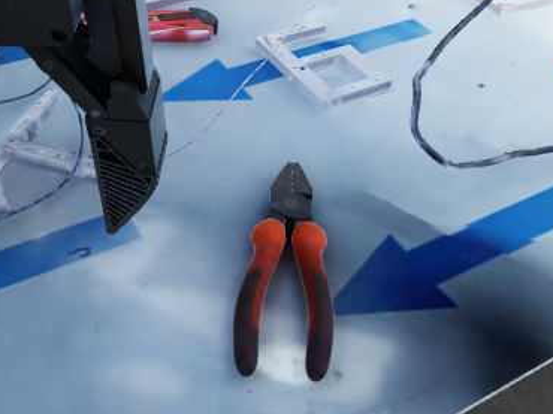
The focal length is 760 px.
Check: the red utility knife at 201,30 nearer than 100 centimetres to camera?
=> Yes
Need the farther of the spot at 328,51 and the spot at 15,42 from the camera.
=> The spot at 328,51
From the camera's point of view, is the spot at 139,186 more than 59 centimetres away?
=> No
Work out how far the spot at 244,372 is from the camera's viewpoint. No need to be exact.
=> 41 centimetres
